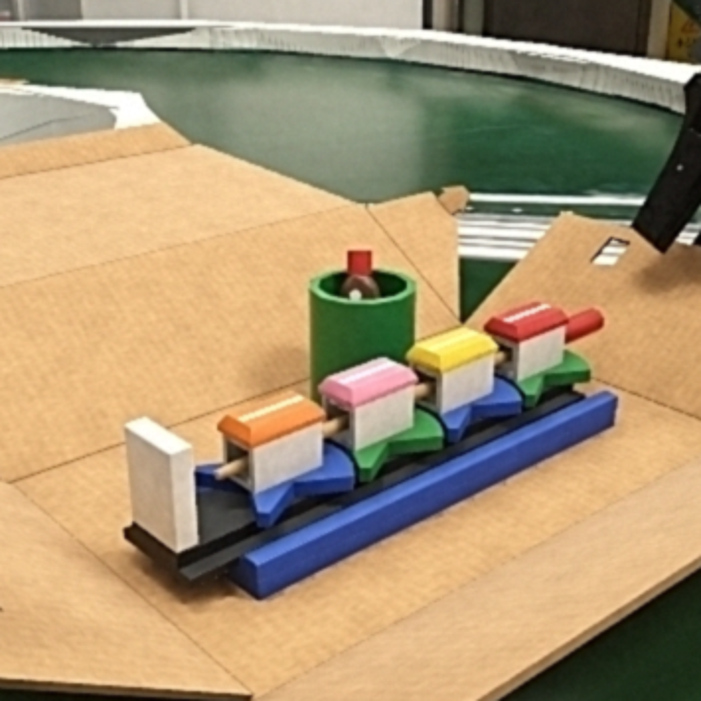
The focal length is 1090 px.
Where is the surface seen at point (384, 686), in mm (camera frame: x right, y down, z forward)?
(8, 85, 274)

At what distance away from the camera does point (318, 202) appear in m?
0.609

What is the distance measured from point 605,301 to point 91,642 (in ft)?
1.088

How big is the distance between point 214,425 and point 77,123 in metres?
0.655

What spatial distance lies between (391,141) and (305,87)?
319 millimetres

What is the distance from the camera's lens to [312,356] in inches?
18.72

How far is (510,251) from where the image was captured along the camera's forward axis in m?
0.714

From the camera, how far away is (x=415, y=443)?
402 millimetres

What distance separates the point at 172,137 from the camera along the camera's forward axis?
2.330 ft

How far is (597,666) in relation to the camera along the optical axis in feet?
1.071

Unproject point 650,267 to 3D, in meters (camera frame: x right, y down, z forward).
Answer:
(0.149, -0.041, 0.543)

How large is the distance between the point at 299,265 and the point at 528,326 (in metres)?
0.156

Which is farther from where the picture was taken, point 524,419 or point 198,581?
point 524,419

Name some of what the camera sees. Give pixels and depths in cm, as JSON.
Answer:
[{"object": "blue slab", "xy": [346, 542], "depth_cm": 36.9}]

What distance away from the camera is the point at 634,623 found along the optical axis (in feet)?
1.135

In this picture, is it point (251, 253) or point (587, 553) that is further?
point (251, 253)

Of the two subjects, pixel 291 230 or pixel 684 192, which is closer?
pixel 684 192

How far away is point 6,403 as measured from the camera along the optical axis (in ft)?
1.453
